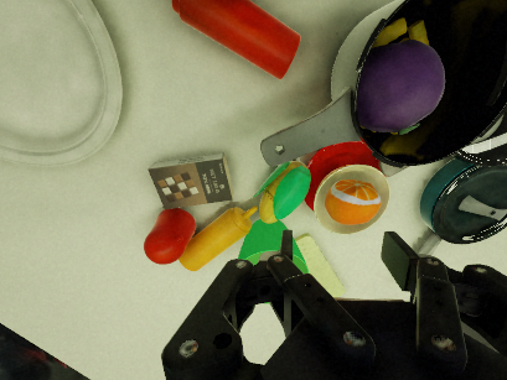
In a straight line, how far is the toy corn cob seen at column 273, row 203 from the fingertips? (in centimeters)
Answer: 9.0 cm.
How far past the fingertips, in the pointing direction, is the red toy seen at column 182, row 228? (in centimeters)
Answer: 7.7 cm.
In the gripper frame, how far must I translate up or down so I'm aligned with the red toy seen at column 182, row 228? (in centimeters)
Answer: Down 3.0 cm.
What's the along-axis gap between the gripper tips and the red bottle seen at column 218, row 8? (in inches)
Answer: 1.9 in.
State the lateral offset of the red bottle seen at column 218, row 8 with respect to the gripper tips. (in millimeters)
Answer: Left 85 mm.
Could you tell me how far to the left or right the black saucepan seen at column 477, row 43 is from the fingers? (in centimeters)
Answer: Right 10.8 cm.
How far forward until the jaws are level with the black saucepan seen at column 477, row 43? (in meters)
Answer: 0.066 m.
